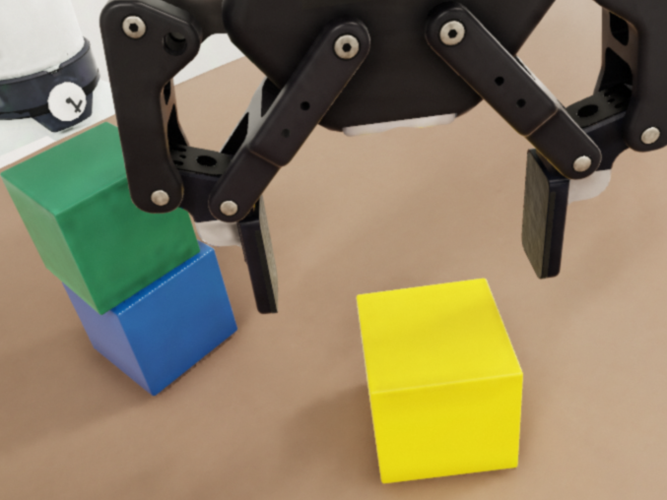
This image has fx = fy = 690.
<question>For this image, determine the depth of the blue block seen at (148, 326). (in millimetres) Tell me briefly.</question>
<answer>Estimated at 274 mm.</answer>
<question>Determine whether the green block seen at (86, 218) is positioned at a distance of less than 150 mm from the camera. Write 1 for yes and 0 for no.</question>
<answer>0</answer>
<question>does the camera sit more than 100 mm from the yellow block seen at (465, 394)
Write 1 for yes and 0 for no.</question>
<answer>1</answer>
